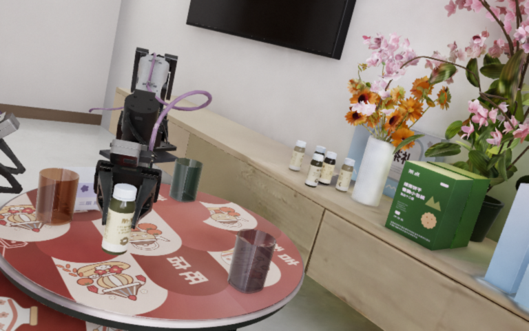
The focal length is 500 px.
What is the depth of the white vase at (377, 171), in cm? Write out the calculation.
Real size ≈ 8.7 cm
Edges: (360, 166), (387, 175)
Size in pixels = √((387 − 360)² + (175 − 166)²) = 28 px
Depth = focal length × real size / size in pixels = 500 × 8.7 / 28 = 155.4 cm
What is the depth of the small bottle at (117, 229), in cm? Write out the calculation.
Real size ≈ 10.8 cm
Edges: (113, 255), (126, 183)
Size in pixels = √((126 − 113)² + (255 − 183)²) = 73 px
Depth = focal length × real size / size in pixels = 500 × 10.8 / 73 = 74.0 cm
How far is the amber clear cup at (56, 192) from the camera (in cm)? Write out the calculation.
Real size ≈ 11.0 cm
Edges: (54, 225), (59, 168)
Size in pixels = √((59 − 54)² + (225 − 168)²) = 57 px
Depth = focal length × real size / size in pixels = 500 × 11.0 / 57 = 96.5 cm
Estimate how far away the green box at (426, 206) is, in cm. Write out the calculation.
Real size ≈ 19.8 cm
Edges: (414, 241), (440, 167)
Size in pixels = √((440 − 414)² + (241 − 167)²) = 78 px
Depth = focal length × real size / size in pixels = 500 × 19.8 / 78 = 126.9 cm
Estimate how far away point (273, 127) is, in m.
2.219
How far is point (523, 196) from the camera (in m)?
1.043
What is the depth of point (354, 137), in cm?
179.9
